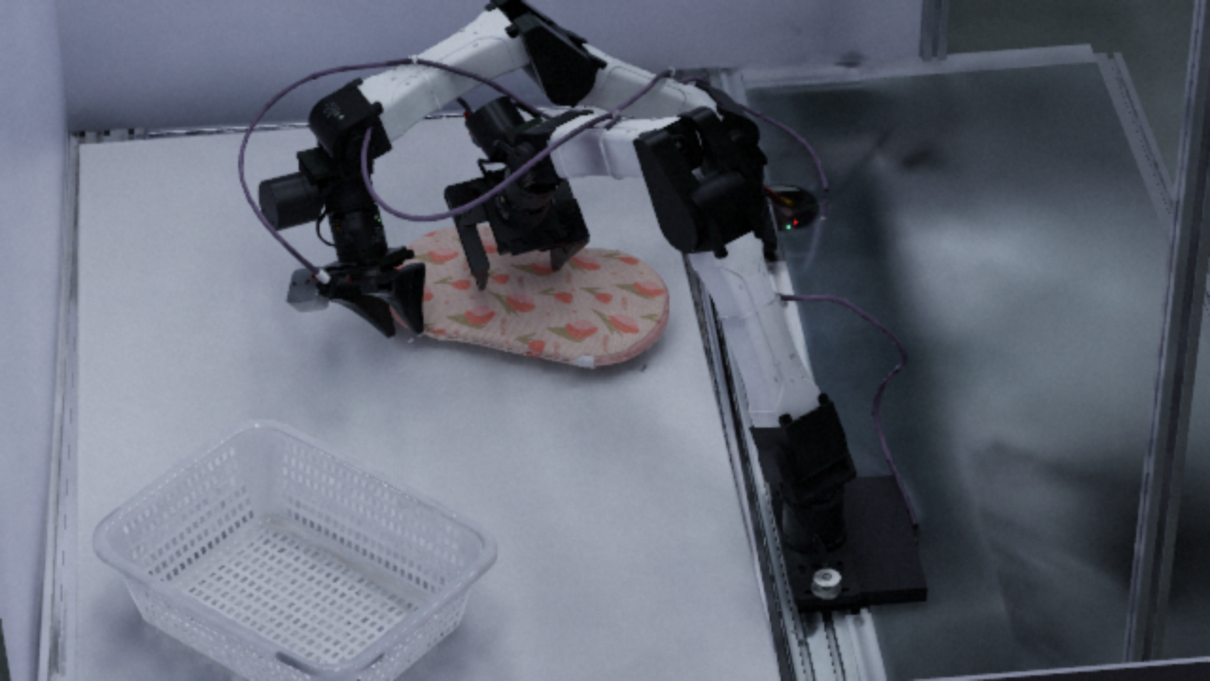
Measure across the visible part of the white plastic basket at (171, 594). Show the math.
True size ≈ 33.7 cm
Opposite edges: (149, 484), (438, 642)
Apparent size = sqrt((438 - 149)^2 + (642 - 484)^2) = 329 px
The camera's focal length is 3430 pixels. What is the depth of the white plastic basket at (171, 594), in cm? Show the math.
Depth = focal length * true size / apparent size = 3430 * 33.7 / 329 = 351.3 cm
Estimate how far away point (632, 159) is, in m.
3.49
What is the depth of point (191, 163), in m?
4.15
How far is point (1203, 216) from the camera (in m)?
2.98
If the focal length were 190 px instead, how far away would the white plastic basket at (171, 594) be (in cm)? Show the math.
Depth = focal length * true size / apparent size = 190 * 33.7 / 329 = 19.5 cm
